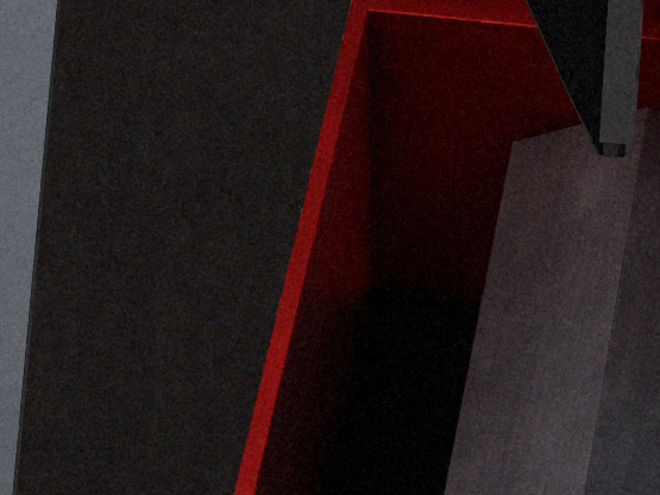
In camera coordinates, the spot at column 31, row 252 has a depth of 89.4 in.
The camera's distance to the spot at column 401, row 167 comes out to 37.2 in.
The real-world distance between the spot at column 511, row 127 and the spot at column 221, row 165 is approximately 6.3 in.
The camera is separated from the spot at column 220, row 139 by 42.7 in.
